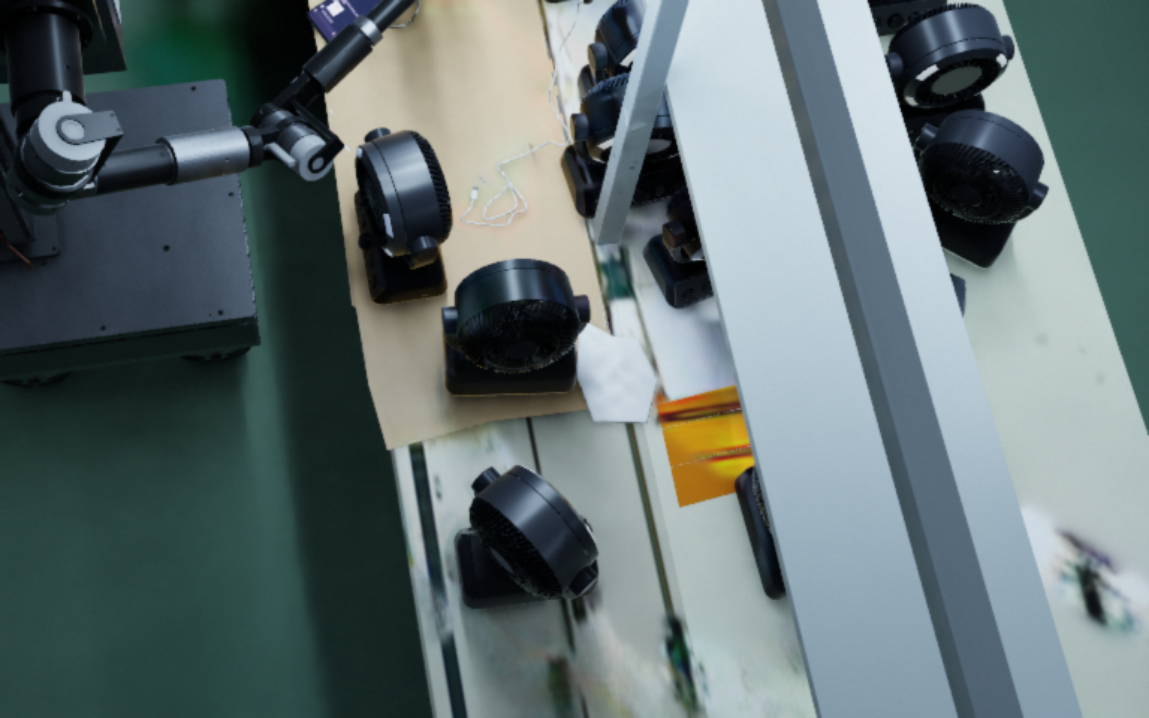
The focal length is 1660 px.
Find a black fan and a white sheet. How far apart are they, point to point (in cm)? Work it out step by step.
Black fan: at (491, 349), depth ≈ 238.5 cm
White sheet: at (606, 392), depth ≈ 257.4 cm
Offset across the image ≈ 18.2 cm
Depth offset = 257.4 - 238.5 = 18.9 cm
Straight-line distance = √(offset across the image² + depth offset²) = √(18.2² + 18.9²) = 26.2 cm
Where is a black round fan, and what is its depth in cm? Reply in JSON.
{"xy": [386, 220], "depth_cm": 240.9}
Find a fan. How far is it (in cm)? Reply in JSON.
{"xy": [943, 156], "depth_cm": 254.4}
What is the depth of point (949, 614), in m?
1.366
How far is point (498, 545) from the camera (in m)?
2.256
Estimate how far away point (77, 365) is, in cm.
304.8
